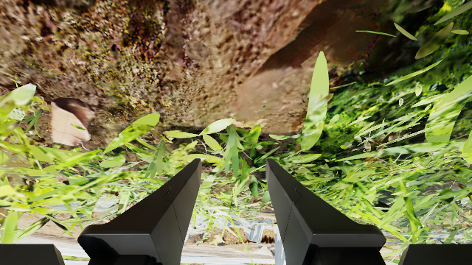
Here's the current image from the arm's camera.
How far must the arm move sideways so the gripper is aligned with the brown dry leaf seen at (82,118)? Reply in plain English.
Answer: My estimate is 119 millimetres to the left.
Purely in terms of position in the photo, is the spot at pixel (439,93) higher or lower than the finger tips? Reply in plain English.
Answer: In the photo, the spot at pixel (439,93) appears higher than the finger tips.
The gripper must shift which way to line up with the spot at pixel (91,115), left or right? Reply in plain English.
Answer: Going by the photo, left.
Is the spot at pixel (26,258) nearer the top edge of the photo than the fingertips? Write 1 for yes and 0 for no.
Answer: 0.
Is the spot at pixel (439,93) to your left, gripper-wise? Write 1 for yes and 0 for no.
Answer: 0
